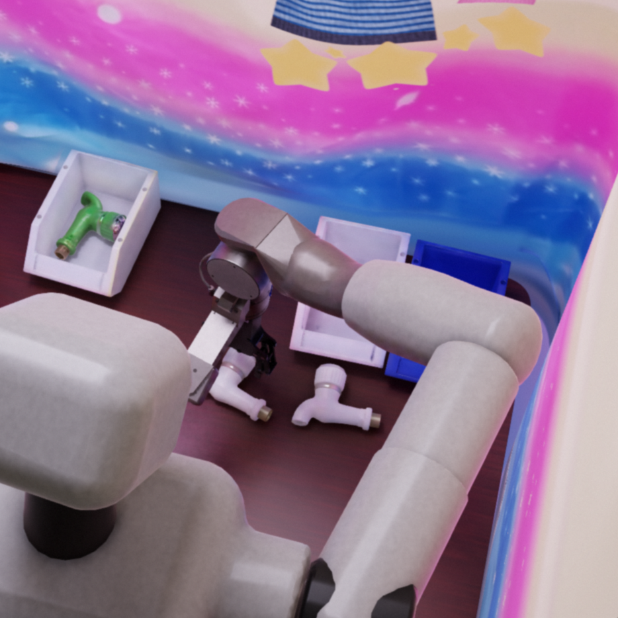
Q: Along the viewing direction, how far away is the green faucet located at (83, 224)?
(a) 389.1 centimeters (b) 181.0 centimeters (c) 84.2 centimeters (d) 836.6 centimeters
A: b
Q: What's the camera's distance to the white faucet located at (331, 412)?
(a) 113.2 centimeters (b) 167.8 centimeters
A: b
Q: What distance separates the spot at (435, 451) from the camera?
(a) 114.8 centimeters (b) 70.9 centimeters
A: a
